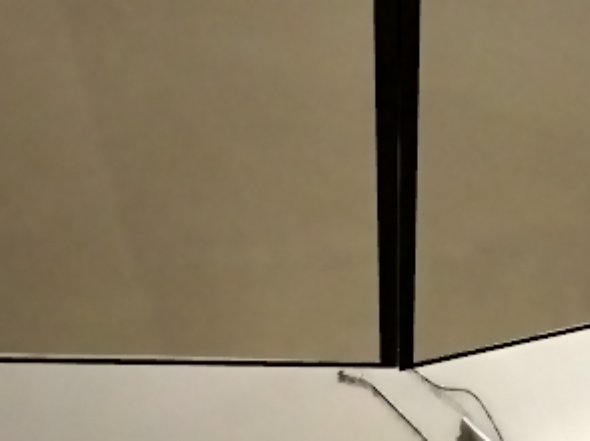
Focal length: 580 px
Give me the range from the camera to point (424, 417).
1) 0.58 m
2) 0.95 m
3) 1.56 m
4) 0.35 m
1) 0.58 m

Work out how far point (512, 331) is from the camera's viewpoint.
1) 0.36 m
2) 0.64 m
1) 0.36 m

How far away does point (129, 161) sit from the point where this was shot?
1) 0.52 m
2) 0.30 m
2) 0.30 m

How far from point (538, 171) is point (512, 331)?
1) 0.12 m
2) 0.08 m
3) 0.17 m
1) 0.12 m

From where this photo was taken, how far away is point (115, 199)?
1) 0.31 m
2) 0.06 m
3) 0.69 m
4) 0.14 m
1) 0.31 m

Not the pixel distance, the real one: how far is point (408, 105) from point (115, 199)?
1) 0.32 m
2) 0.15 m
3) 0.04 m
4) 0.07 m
2) 0.15 m

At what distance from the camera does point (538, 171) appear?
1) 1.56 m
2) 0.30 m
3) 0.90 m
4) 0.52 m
2) 0.30 m

